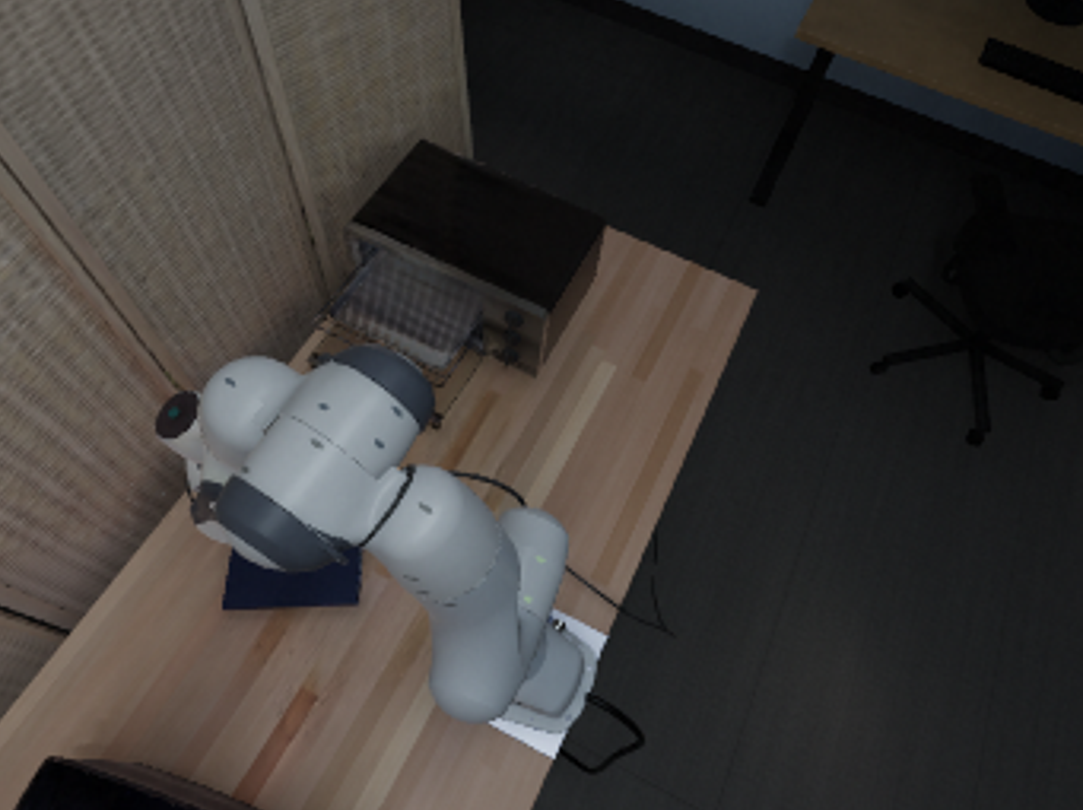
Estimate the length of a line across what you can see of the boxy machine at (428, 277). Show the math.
True size ~ 43.3 cm
Edges: (343, 233), (556, 343)
Apparent size = sqrt((556 - 343)**2 + (343 - 233)**2) = 240 px
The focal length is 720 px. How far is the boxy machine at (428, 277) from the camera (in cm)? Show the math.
Depth = focal length * true size / apparent size = 720 * 43.3 / 240 = 129.9 cm
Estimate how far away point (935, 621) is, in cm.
205.5
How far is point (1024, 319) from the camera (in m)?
1.99
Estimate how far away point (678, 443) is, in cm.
138.3
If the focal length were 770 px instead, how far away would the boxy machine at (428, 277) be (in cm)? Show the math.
Depth = focal length * true size / apparent size = 770 * 43.3 / 240 = 138.9 cm
